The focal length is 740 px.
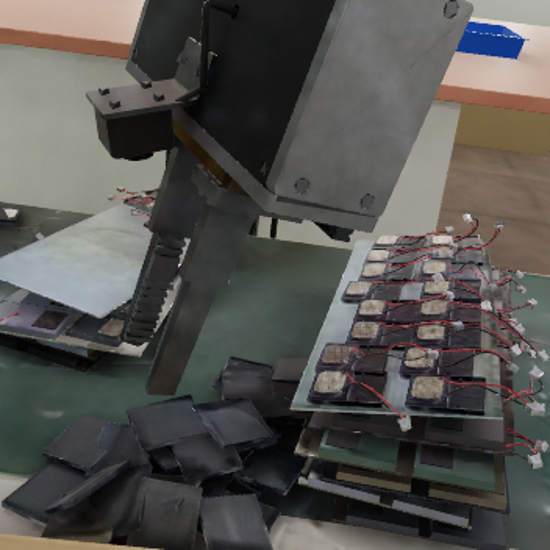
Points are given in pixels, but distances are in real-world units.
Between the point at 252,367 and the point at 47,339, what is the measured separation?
0.361ft

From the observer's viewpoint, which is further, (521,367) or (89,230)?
(89,230)

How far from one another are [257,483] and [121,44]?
1156 mm

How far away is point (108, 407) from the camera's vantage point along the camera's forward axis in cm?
37.4

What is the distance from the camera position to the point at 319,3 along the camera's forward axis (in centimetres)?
21.0

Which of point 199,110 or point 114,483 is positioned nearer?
point 199,110

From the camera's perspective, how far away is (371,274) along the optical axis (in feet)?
1.356

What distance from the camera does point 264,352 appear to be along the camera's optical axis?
1.425 feet

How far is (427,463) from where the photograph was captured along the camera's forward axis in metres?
0.290

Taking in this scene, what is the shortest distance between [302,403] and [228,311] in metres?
0.176

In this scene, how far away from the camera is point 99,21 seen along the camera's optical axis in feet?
5.035

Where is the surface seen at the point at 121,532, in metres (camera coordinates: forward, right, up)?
(0.289, -0.059, -0.098)

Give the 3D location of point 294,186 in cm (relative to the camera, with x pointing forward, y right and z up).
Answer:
(22.2, 0.6, 2.6)

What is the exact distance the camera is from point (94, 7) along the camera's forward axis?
1726 mm

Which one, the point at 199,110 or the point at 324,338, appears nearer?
the point at 199,110

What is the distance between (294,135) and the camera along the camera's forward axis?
21.3 centimetres

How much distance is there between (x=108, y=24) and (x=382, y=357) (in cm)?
135.5
